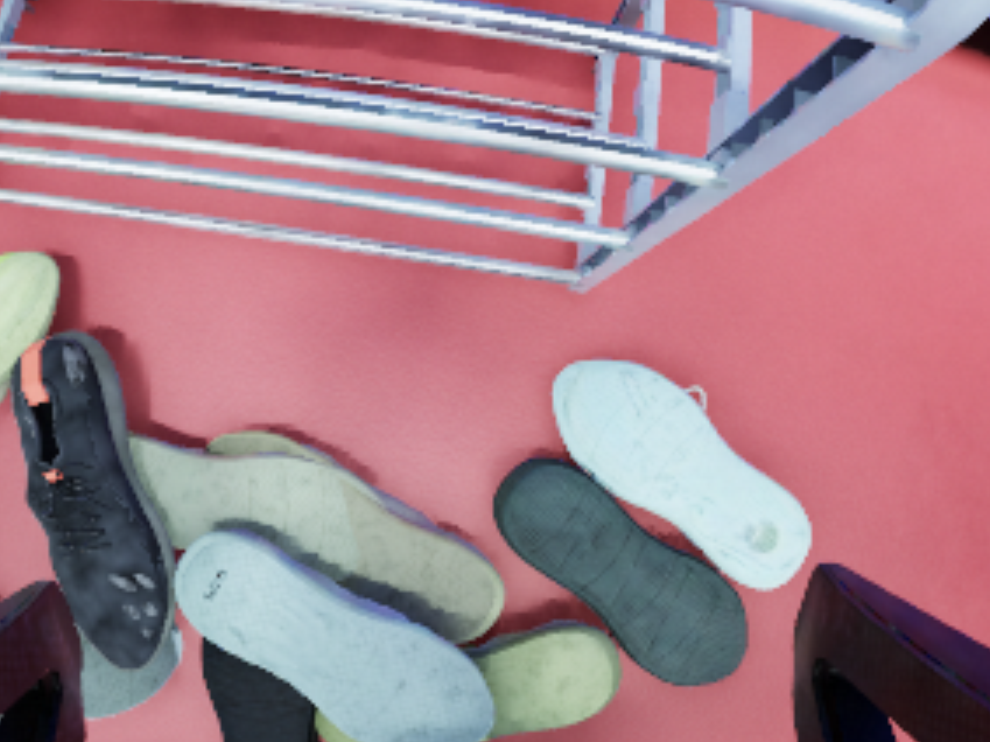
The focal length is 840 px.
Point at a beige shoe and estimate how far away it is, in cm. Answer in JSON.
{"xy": [309, 519], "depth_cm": 64.3}
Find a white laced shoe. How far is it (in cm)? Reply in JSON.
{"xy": [662, 425], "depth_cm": 65.7}
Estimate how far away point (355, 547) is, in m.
0.649
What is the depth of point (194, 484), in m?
0.645
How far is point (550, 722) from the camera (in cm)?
61.1
